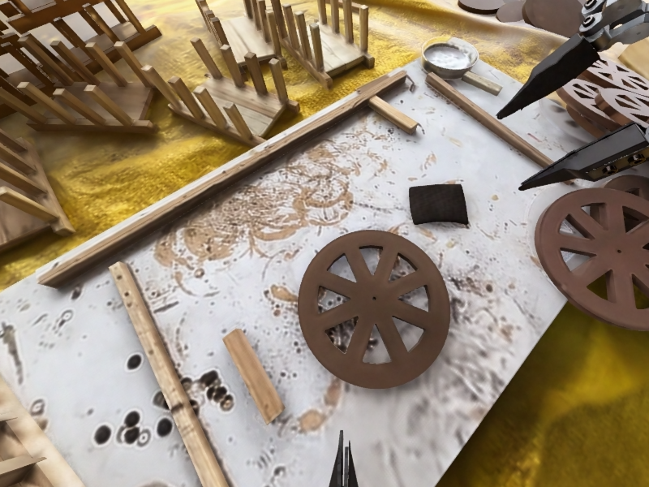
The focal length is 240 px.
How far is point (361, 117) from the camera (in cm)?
31.3
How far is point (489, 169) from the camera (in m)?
0.28
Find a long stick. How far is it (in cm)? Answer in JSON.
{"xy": [148, 218], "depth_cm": 22.8}
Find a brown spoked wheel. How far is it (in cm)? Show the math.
Position in the image: (324, 351)
Endpoints: (373, 229), (373, 388)
Size in the image = 388 − 229 = 159 px
True size ≈ 12.9 cm
Depth = focal length × true size / size in the image = 240 × 12.9 / 159 = 19.5 cm
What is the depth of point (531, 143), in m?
0.30
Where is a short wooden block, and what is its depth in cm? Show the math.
Position in the image: (256, 377)
Endpoints: (231, 331), (276, 417)
Size in the image = √((276 − 231)² + (417 − 331)²) = 97 px
True size ≈ 6.9 cm
Depth = focal length × true size / size in the image = 240 × 6.9 / 97 = 17.1 cm
